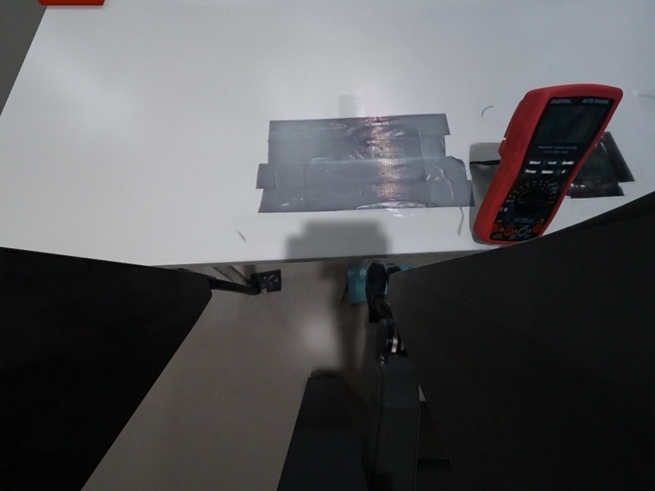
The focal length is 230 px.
what is distance between the teal box at column 358, row 280 and the red multimeter at column 561, row 114
Approx. 85.7 centimeters.

Report the depth value at the teal box at column 358, row 280.
Approx. 103.0 centimeters.

How far away from the viewer does the surface at column 441, row 467 sit?
Approx. 53.9 centimeters.

What's the extra depth of the red multimeter at column 561, row 114 beyond the surface at column 572, row 389?
Approx. 20.2 centimeters.

Tell me the distance from the viewpoint to the surface at column 48, row 2.
Approx. 46.3 centimeters.

